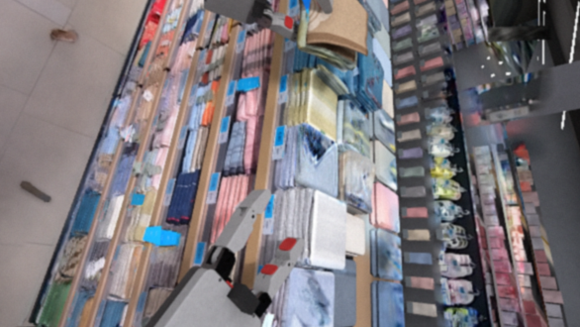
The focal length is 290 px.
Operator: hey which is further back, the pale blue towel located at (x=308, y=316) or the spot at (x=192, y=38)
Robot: spot at (x=192, y=38)
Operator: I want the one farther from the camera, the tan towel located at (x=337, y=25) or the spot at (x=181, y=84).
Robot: spot at (x=181, y=84)
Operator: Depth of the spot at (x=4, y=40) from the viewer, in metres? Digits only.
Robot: 1.41
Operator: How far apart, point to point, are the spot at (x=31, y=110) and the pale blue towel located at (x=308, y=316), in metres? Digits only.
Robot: 1.71
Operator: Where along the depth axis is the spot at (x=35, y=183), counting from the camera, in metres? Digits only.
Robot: 1.45
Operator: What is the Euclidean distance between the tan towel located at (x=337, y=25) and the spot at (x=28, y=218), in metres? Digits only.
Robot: 1.70
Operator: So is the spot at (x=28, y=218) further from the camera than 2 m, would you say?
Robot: No.
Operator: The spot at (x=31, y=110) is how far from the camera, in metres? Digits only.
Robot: 1.47
